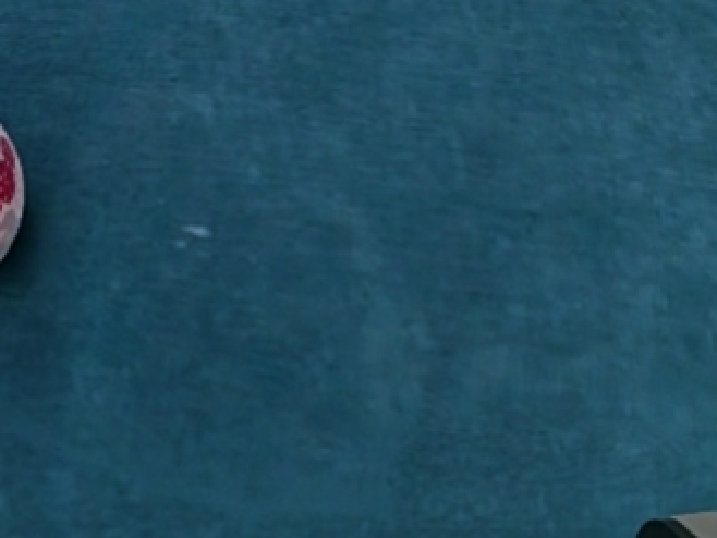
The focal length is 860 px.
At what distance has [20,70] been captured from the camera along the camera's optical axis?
31.2cm

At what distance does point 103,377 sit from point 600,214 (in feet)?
0.643

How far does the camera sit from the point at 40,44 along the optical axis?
31.8 centimetres

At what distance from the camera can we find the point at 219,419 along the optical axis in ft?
0.895

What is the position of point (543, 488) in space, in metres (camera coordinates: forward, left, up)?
(0.282, -0.064, -0.074)

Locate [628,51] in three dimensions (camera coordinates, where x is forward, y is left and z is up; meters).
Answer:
(0.367, -0.124, 0.096)

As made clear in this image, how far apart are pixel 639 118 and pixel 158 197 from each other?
203 millimetres

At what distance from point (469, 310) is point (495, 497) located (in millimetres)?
66

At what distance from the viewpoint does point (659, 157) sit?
1.135 ft

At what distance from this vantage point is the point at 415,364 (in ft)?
0.958

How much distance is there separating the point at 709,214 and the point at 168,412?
9.03 inches

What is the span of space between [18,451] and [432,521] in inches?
5.35

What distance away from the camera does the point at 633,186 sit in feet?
1.108

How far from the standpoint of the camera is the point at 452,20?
14.01 inches

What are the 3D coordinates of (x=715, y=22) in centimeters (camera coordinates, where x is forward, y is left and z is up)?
(38.7, -17.8, 11.6)

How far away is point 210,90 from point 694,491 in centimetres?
23.5

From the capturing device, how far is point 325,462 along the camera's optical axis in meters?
0.273

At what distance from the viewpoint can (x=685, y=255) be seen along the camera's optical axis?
32.9 cm
